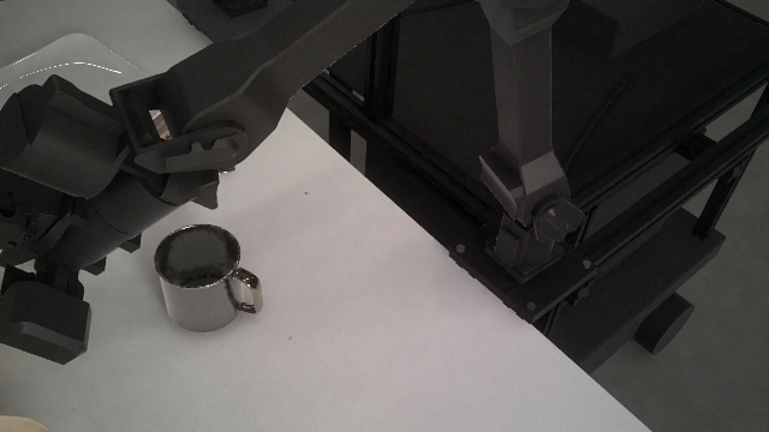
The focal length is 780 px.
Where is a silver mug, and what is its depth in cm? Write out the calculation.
Position in the image: (198, 295)
Edge pixels: (185, 227), (226, 326)
Size in pixels = sqrt((226 - 185)**2 + (326 - 227)**2) = 107 px
True size ~ 10.9 cm
Distance from the camera = focal length * true size / size in pixels = 780 * 10.9 / 107 = 79.5 cm
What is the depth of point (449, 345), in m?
0.799
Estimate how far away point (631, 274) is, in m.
1.544
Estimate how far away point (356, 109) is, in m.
1.098
